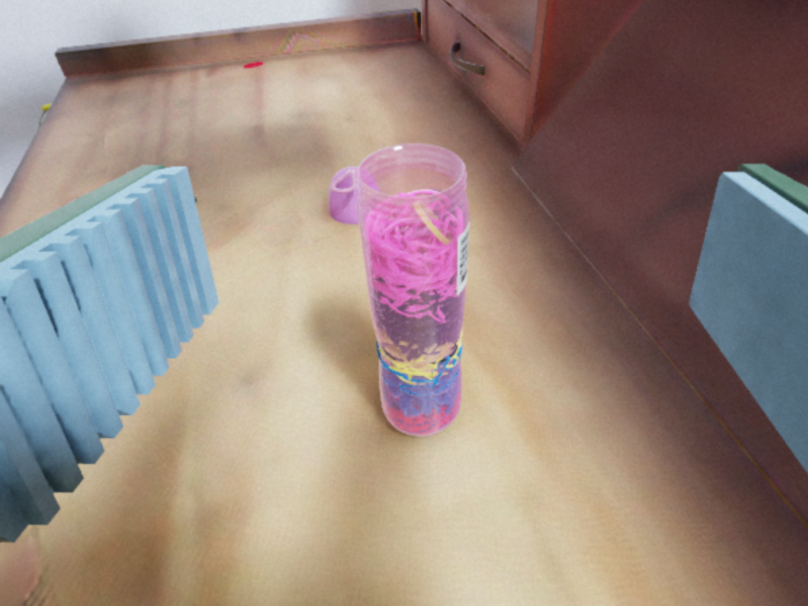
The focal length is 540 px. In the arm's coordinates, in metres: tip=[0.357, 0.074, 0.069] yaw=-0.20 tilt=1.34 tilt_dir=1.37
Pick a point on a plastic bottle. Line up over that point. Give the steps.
Plastic bottle: at (404, 257)
Going straight down, the gripper lands at: (443, 597)
Error right in the picture ≈ -0.014 m
Error up in the picture ≈ 0.059 m
Picture right, in the arm's axes = (cos(yaw), sin(yaw)) = (cos(-0.20), sin(-0.20)) = (0.980, -0.199)
Picture up, in the arm's axes = (-sin(yaw), cos(yaw)) = (0.199, 0.980)
Move = error right · picture right + error up · picture up = -0.014 · (0.980, -0.199) + 0.059 · (0.199, 0.980) = (-0.002, 0.061) m
Goal = tip + move = (0.357, 0.074) + (-0.002, 0.061) = (0.355, 0.135) m
Length of the move = √((-0.002)² + 0.061²) = 0.061 m
Lined up already (within 0.02 m)? 0.061 ≥ 0.02, so no
